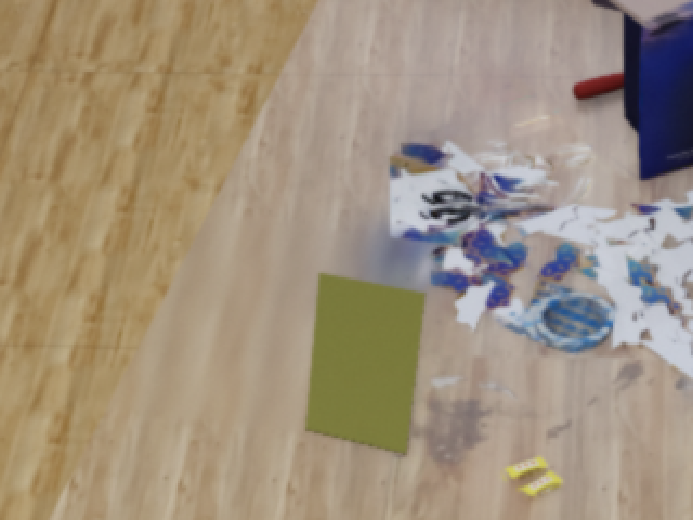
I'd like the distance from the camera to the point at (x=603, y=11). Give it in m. 4.03
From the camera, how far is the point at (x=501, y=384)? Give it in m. 3.39
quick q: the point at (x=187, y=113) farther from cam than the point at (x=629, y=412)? Yes
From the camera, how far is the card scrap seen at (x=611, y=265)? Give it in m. 3.56
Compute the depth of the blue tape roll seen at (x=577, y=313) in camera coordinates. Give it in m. 3.49
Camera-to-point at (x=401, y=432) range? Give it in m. 3.34
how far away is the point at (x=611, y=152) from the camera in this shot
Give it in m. 3.75
